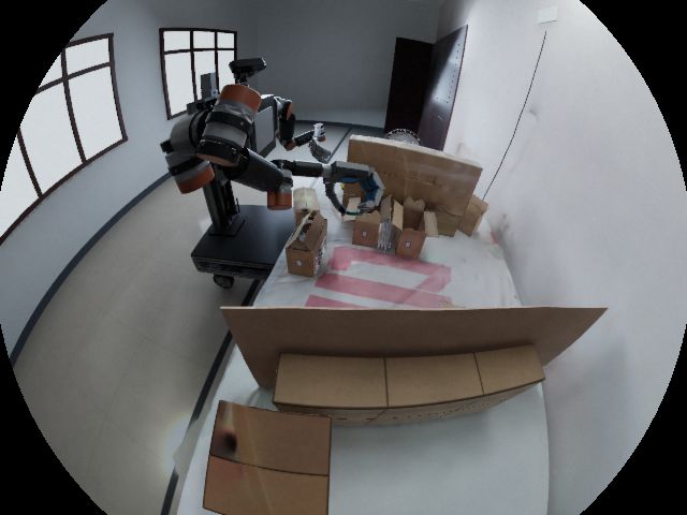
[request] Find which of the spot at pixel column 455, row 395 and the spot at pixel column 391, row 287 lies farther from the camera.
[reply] The more distant is the spot at pixel column 391, row 287.
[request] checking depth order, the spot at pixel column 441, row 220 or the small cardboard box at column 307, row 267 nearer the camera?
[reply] The small cardboard box at column 307, row 267, I think.
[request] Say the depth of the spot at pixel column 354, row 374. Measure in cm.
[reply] Looks like 42.1 centimeters.
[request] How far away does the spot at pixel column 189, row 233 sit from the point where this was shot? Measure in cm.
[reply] The spot at pixel column 189, row 233 sits about 181.7 centimeters away.
